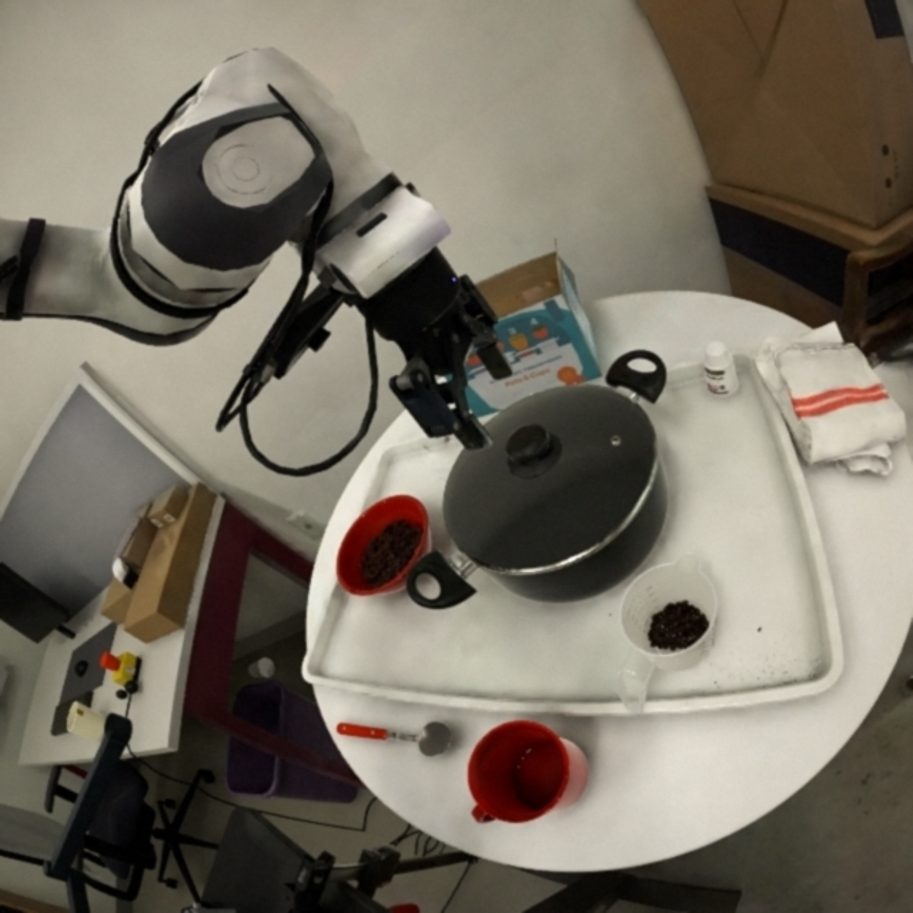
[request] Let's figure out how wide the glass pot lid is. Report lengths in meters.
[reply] 0.239 m
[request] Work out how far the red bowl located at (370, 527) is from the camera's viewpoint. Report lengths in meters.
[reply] 0.680 m
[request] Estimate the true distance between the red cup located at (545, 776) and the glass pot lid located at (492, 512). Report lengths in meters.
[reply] 0.273 m
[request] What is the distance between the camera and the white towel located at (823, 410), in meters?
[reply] 0.380 m
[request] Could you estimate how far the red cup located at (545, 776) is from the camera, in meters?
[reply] 0.351 m
